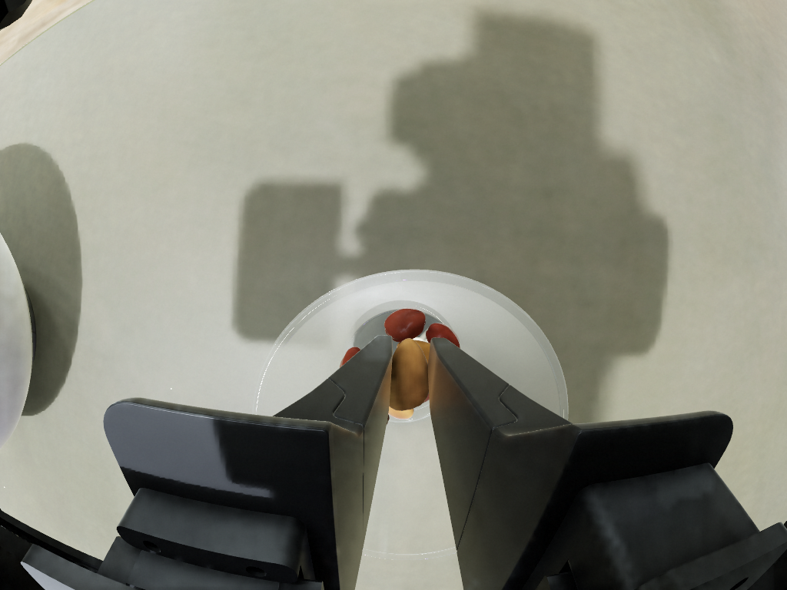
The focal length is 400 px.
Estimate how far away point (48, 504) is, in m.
0.174
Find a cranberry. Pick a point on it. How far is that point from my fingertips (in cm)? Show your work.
Where the fingertips would meet: pixel (407, 353), depth ≈ 11.2 cm
Cranberry: pixel (413, 324), depth ≈ 14.5 cm
Forward = object depth − fingertip depth = 14.5 − 11.2 = 3.3 cm
Right of the fingertips ≈ 0.3 cm
Down from the fingertips ≈ -0.6 cm
Straight-line distance = √(forward² + right² + down²) = √(3.3² + 0.3² + (-0.6)²) = 3.4 cm
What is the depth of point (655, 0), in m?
0.158
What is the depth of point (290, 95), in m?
0.162
